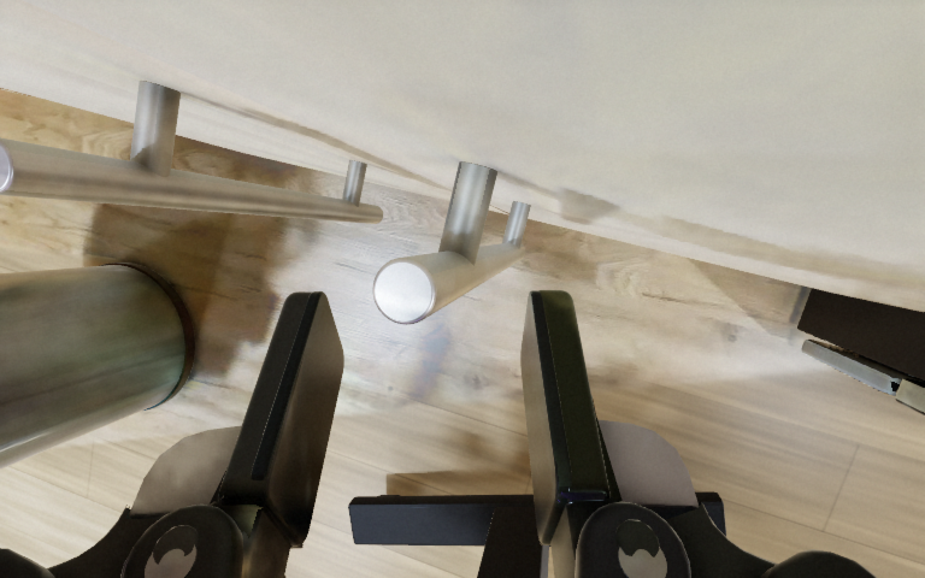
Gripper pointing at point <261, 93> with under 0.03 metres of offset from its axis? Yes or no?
No
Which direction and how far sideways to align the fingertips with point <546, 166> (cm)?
Just about 2.1 centimetres right.
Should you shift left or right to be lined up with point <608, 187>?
Right!
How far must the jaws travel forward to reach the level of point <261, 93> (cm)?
Approx. 1.8 centimetres.
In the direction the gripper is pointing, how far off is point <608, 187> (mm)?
17 millimetres more.
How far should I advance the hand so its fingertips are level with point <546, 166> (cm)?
Roughly 1.3 centimetres ahead of the tips.
